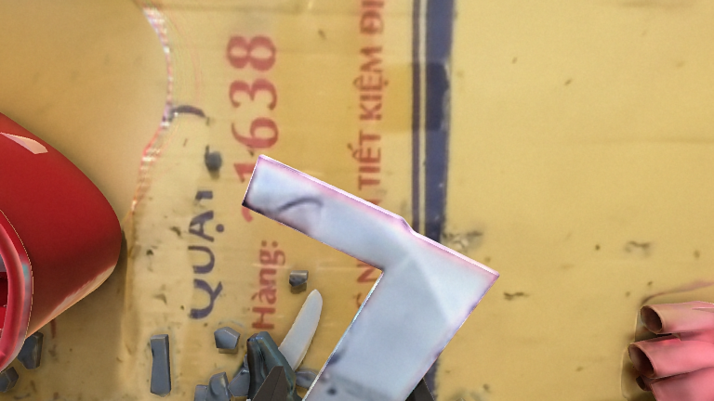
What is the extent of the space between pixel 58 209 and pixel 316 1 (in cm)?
20.1

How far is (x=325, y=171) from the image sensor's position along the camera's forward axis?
221mm

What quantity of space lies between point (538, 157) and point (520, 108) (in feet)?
0.12

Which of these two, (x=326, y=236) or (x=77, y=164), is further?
(x=77, y=164)

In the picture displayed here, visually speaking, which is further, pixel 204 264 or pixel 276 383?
pixel 204 264

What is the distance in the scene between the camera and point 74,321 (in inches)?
9.05

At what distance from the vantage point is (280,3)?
0.21 meters

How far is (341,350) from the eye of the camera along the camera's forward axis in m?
0.10

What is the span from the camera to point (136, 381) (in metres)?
0.23

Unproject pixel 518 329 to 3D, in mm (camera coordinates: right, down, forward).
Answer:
(123, 99, 237)

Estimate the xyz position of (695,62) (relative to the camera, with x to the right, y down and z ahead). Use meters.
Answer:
(0.243, -0.099, 0.223)

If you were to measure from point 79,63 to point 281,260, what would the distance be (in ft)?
0.62

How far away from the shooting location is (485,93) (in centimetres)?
21.7

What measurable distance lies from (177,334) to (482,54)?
11.82 inches

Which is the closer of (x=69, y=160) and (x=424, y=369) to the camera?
(x=424, y=369)

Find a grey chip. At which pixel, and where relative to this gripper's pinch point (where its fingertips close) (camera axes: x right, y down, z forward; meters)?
(163, 359), offset (-0.139, 0.056, 0.121)

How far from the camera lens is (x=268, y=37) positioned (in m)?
0.21

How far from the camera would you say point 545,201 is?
226 millimetres
